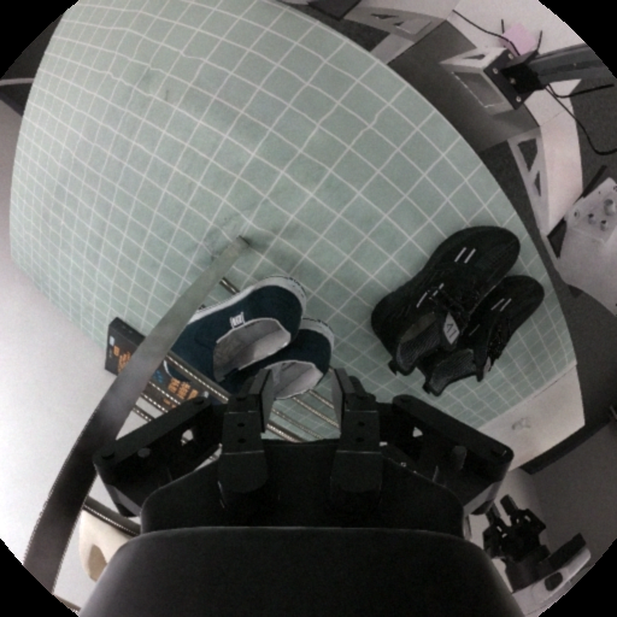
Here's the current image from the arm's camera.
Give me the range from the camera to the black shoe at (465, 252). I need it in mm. 301 millimetres
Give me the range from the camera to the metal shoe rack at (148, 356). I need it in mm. 165 millimetres
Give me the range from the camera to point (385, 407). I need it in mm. 107 millimetres
